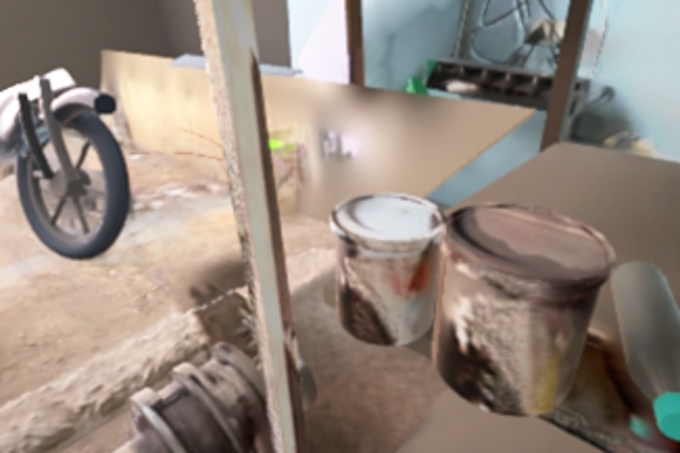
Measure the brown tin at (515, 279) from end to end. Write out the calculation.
Real size ≈ 14.2 cm
Edges: (471, 403), (541, 207)
Apparent size = √((541 - 471)² + (403 - 207)²) = 208 px
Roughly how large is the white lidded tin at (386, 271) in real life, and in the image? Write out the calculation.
Real size ≈ 11.8 cm
Edges: (386, 194), (386, 346)
Apparent size = 346 - 194 = 152 px
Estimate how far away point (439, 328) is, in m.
0.28
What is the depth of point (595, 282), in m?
0.22
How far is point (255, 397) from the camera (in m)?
0.66
